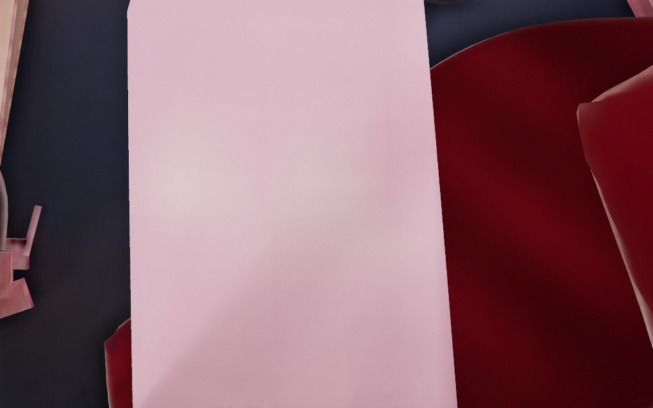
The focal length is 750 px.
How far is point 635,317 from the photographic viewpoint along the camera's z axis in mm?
166

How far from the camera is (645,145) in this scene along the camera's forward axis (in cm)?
12.0

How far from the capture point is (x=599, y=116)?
0.422 ft

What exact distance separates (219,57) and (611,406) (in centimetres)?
11.9

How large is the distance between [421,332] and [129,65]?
0.06 meters

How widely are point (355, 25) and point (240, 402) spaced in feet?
0.20

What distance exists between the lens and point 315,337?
113 millimetres

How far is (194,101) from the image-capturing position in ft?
0.39

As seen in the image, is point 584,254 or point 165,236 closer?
point 165,236

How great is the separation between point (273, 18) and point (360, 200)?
0.108ft

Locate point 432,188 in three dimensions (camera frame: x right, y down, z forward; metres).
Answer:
(0.017, -0.002, 0.118)

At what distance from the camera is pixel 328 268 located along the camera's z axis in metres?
0.12

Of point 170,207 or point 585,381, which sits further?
point 585,381

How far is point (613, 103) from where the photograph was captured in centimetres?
12.7

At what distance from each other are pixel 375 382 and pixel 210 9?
0.06m

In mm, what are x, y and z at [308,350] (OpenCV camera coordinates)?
(-3, 22, 113)

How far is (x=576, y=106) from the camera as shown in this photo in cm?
15.9

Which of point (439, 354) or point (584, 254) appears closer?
point (439, 354)

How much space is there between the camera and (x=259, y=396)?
11.2cm

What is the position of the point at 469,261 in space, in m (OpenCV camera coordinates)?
(0.031, 0.012, 0.162)

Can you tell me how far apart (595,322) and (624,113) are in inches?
2.33
